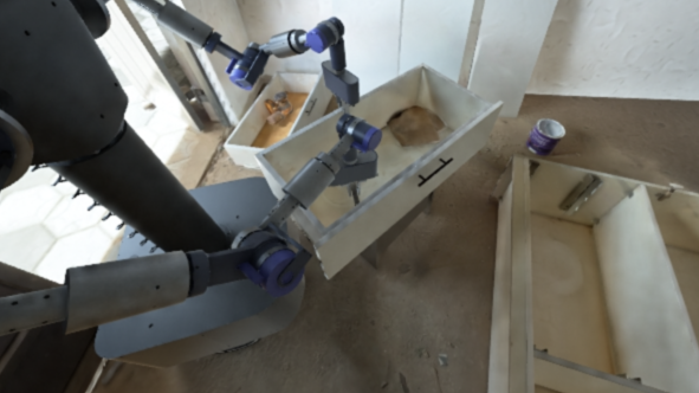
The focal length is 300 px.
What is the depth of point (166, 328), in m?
0.919
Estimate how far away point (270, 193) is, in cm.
124.5
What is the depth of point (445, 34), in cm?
189.4
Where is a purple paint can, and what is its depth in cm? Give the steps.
Location: (545, 130)
Edges: (533, 152), (555, 120)
Size in pixels = √((555 - 533)² + (152 - 120)²) = 39 px
Real size ≈ 24.8 cm
Distance = focal length × real size / size in pixels = 300 × 24.8 / 39 = 190.8 cm
